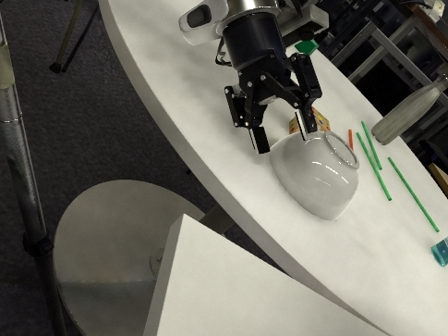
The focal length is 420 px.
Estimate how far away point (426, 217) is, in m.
1.05
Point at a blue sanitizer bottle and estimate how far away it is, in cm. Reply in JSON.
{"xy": [445, 248], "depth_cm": 86.3}
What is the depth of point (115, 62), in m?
1.99
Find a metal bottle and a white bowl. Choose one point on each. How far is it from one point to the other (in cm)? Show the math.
Metal bottle: at (399, 125), depth ≈ 119.5 cm
White bowl: at (306, 169), depth ≈ 59.2 cm
Difference in the image plane ≈ 34.7 cm
Depth difference = 119.5 - 59.2 = 60.3 cm
Distance = √(difference in the image plane² + depth difference²) = √(34.7² + 60.3²) = 69.6 cm
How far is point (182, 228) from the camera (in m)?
0.41
